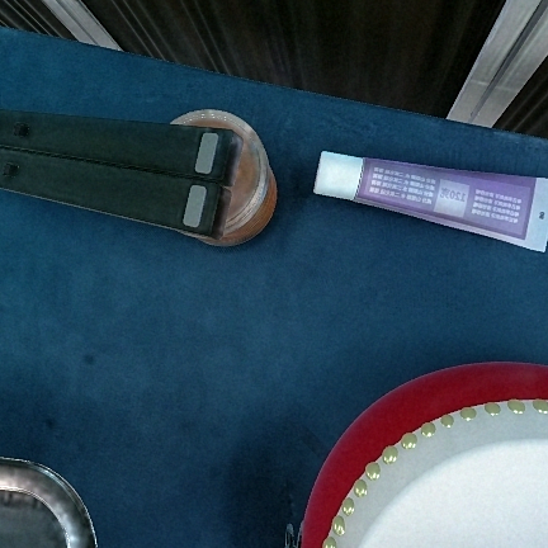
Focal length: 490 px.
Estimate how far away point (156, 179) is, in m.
0.299
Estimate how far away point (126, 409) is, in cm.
38.1
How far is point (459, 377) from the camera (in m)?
0.261
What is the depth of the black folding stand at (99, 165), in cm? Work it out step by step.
Physical size ≈ 6.3 cm
Endpoints: (89, 210), (110, 118)
Apparent size = sqrt((110 - 89)^2 + (210 - 118)^2) = 94 px
Distance = focal length * physical size / apparent size = 490 * 6.3 / 94 = 32.8 cm
